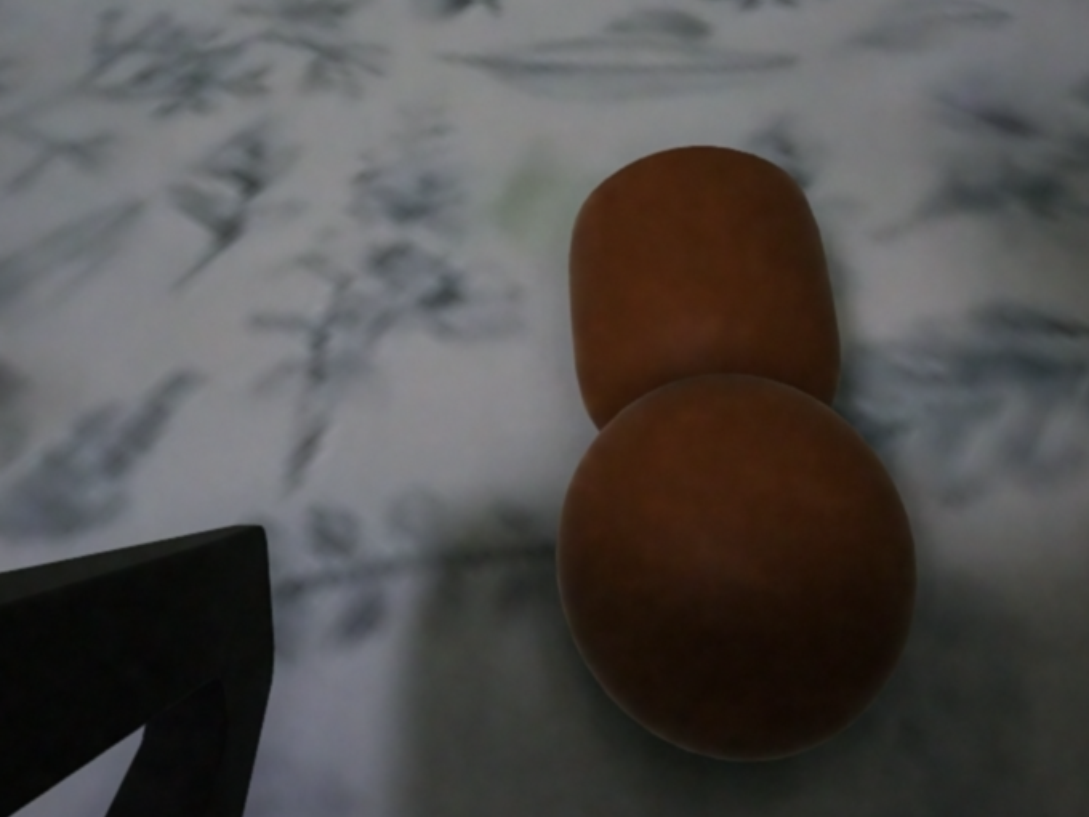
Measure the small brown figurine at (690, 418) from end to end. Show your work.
Actual size ≈ 6.6 cm
Edges: (614, 173), (794, 754)
Size in pixels = sqrt((794 - 614)^2 + (754 - 173)^2) = 608 px
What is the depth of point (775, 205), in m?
0.118
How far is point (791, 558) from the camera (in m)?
0.088
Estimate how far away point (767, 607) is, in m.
0.087
